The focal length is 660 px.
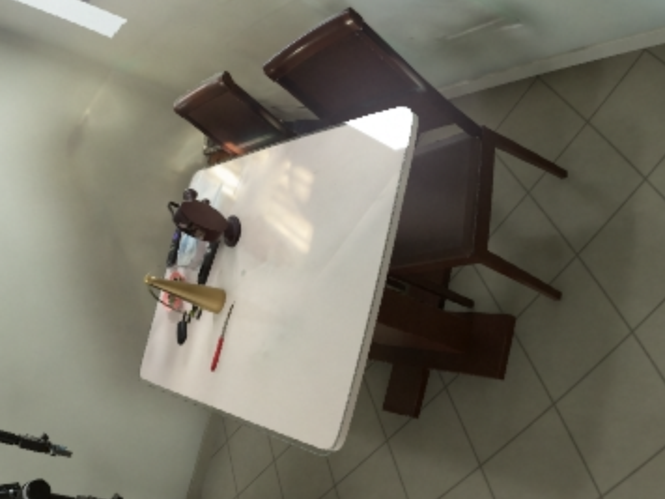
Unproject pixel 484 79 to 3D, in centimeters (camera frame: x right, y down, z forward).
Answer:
(60.8, -65.9, 249.7)

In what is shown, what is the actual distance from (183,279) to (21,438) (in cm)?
86.0

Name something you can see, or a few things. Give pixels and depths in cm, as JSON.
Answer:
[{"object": "gold cone fly fan", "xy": [206, 294], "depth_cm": 194.3}, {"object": "dark wooden chair", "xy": [447, 204], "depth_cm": 183.9}]

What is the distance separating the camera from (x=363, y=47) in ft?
5.561

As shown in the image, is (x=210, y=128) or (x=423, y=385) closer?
(x=423, y=385)

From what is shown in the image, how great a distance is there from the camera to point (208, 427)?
332.7 cm

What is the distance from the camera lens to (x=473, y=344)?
7.138 feet

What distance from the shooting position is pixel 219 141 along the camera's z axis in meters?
2.558

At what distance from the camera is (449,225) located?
1.808 meters

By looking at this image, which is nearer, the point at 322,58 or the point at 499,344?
the point at 322,58

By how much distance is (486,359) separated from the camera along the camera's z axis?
2.110 m

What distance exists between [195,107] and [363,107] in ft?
2.531

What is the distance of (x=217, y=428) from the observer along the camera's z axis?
11.021ft

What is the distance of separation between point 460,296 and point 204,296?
2.879ft

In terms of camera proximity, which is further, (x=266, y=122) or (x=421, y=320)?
(x=266, y=122)

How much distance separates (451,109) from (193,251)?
0.974 m

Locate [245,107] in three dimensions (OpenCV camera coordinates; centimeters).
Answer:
(-29.2, -49.7, 226.0)

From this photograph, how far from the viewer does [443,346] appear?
2133mm
